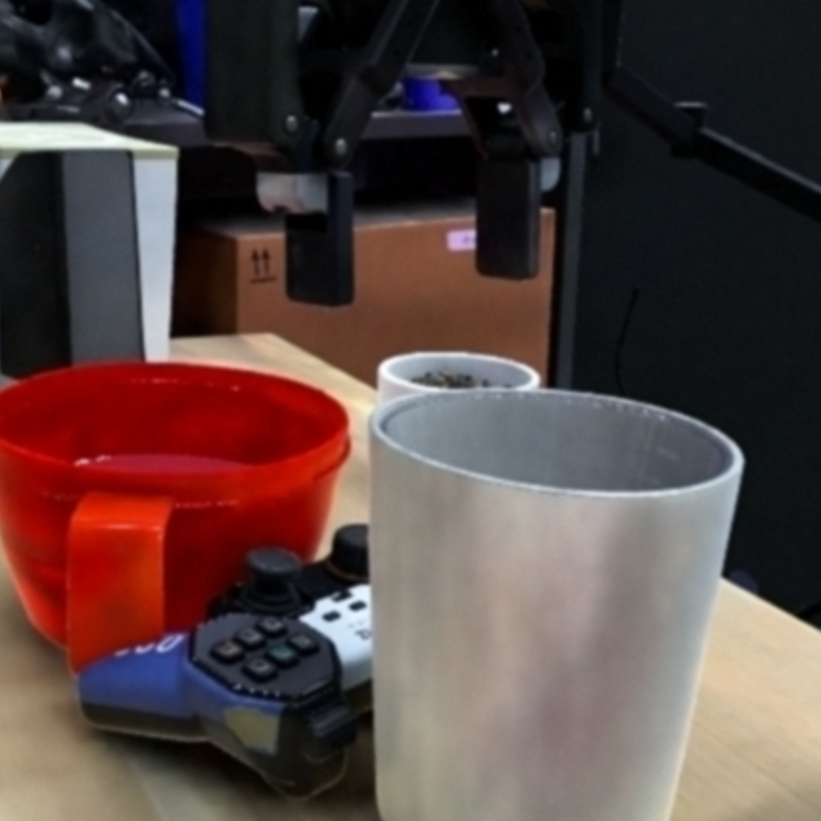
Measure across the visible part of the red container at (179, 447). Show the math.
Real size ≈ 14.1 cm
Edges: (1, 546), (346, 412)
Size in the image = √((346 − 1)² + (546 − 412)²) = 370 px
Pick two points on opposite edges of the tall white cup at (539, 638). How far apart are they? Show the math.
Real size ≈ 8.6 cm
Edges: (372, 638), (707, 638)
Size in the image = 707 − 372 = 335 px
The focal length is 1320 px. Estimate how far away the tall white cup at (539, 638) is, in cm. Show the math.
Distance from the camera = focal length × real size ÷ size in the image = 1320 × 8.6 ÷ 335 = 33.9 cm
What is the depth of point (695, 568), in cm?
32.4
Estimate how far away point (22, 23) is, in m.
1.254
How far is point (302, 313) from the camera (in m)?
1.423
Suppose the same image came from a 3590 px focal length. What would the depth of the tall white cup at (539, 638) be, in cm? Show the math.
Distance from the camera = focal length × real size ÷ size in the image = 3590 × 8.6 ÷ 335 = 92.2 cm
